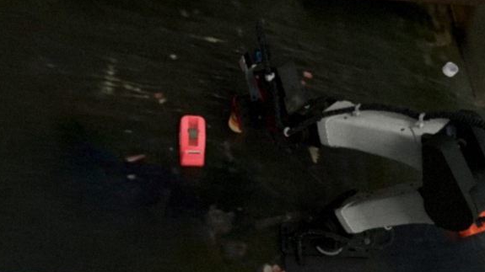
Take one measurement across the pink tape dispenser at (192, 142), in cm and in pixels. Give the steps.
Physical size: about 10.6 cm
Edges: (192, 116), (192, 165)
Size in pixels = 165 - 116 = 49 px
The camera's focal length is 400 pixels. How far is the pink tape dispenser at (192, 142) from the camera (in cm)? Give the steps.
Depth = focal length * physical size / size in pixels = 400 * 10.6 / 49 = 86.5 cm
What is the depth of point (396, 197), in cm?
58.9
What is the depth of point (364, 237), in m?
0.870
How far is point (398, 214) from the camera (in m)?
0.601
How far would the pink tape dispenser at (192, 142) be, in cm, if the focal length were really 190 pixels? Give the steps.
Depth = focal length * physical size / size in pixels = 190 * 10.6 / 49 = 41.1 cm
